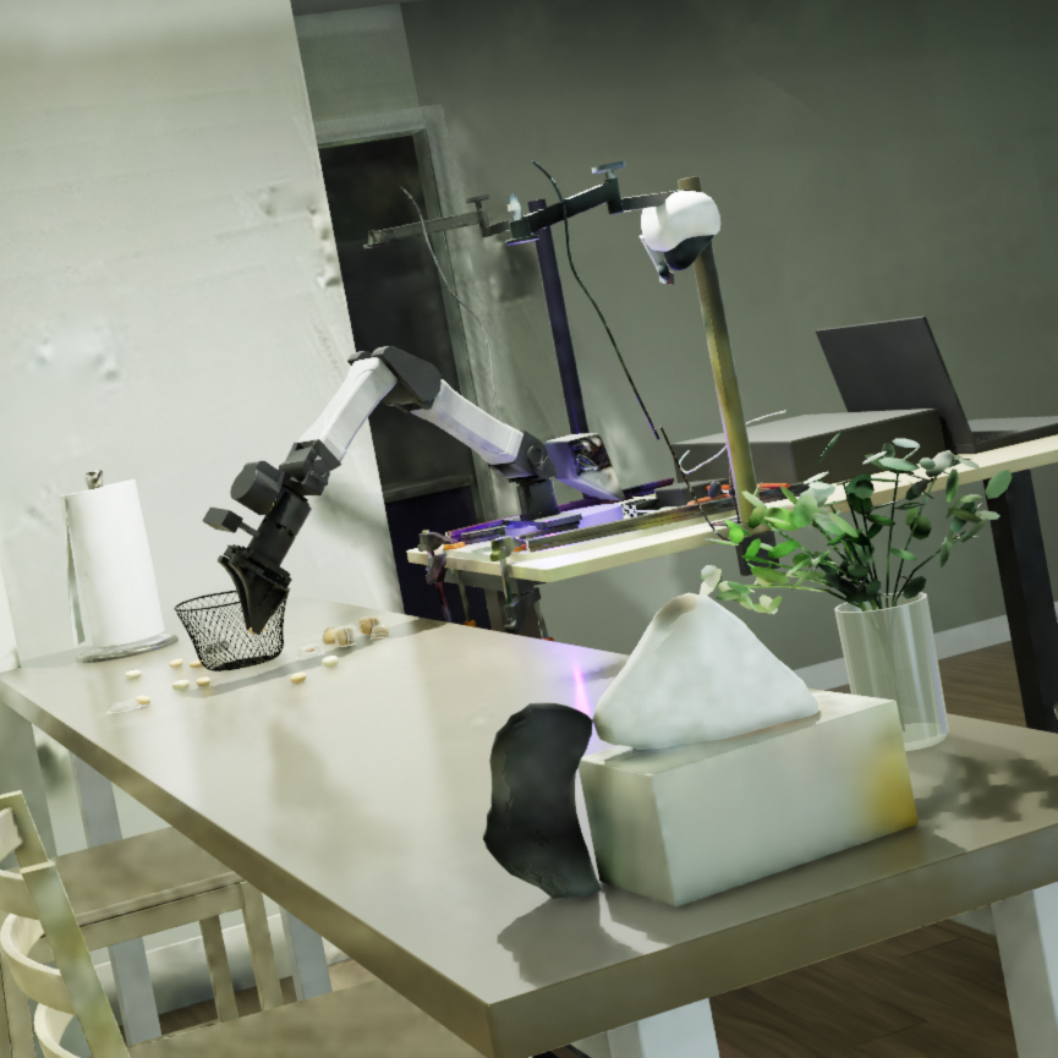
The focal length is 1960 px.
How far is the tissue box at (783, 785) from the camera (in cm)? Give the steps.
Physical size: about 25.4 cm
Edges: (592, 842), (904, 750)
Size in the image = sqrt((904 - 592)^2 + (842 - 750)^2) = 325 px
Depth = focal length * physical size / size in the image = 1960 * 25.4 / 325 = 153.2 cm
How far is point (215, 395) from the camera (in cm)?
448.2
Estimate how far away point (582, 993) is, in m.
1.328
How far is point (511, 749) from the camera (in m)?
1.463
